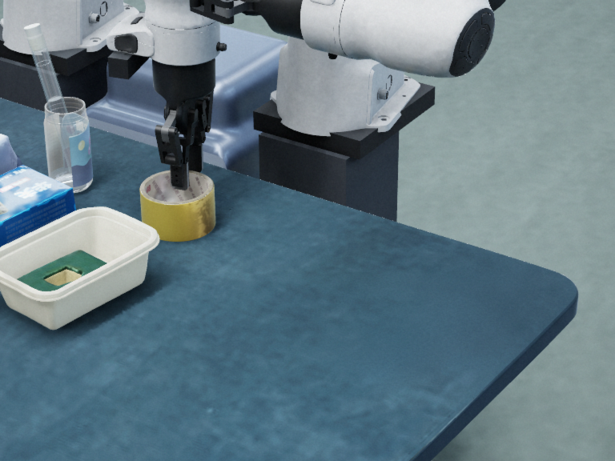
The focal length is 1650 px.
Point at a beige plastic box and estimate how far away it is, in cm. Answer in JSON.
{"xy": [119, 234], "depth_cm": 191.8}
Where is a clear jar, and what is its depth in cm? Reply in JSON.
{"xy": [71, 146], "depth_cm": 205.6}
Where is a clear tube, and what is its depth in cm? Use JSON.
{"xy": [55, 105], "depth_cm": 205.3}
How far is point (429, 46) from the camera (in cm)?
156.4
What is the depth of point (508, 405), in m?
2.964
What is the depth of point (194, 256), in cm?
195.8
